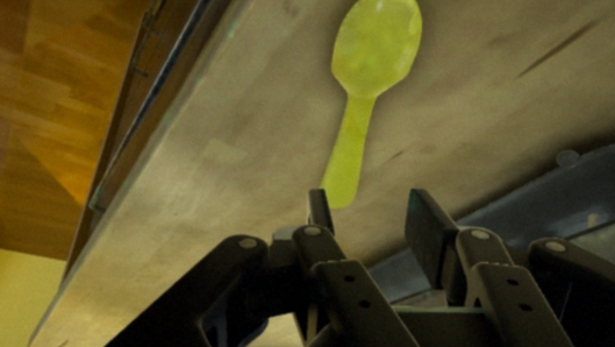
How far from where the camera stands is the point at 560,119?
0.222 metres

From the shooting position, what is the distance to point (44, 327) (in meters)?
0.536

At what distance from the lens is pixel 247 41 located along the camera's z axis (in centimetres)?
17.6

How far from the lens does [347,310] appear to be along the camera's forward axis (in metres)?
0.085

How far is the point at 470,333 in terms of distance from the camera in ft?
0.298

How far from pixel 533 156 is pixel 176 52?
257 mm

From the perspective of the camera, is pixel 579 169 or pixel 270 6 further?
pixel 579 169

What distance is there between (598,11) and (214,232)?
0.840ft

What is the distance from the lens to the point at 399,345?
7.7 centimetres

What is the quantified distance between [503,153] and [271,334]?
1.405ft

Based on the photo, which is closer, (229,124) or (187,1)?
(229,124)

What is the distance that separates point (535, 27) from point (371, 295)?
5.57 inches

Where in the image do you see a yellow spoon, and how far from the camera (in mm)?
(393, 28), 158 mm

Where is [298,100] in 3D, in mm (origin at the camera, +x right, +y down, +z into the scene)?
(-5, -35, 206)

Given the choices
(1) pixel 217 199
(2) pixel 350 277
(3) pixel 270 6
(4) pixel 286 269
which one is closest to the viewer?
(2) pixel 350 277

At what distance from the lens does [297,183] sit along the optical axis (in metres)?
0.266

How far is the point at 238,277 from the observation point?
4.18 inches

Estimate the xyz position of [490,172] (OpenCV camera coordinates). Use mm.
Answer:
(107, 0, 261)
